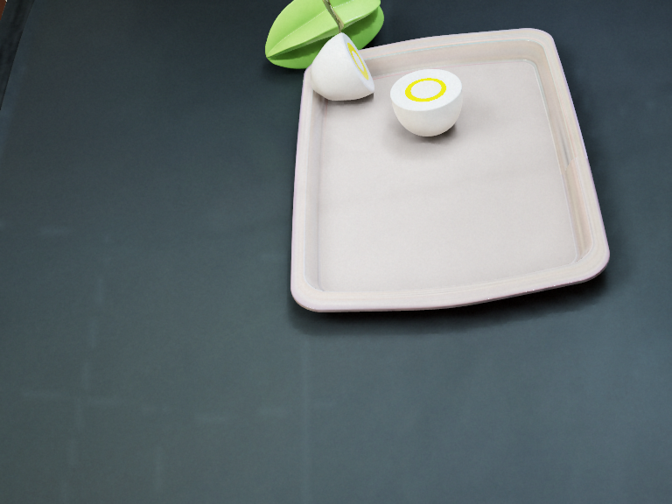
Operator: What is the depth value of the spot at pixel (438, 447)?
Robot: ~43.2 cm
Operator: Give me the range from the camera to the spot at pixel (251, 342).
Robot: ~49.4 cm
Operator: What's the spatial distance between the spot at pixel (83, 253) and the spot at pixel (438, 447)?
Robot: ~23.5 cm
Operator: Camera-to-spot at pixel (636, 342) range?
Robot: ~45.4 cm
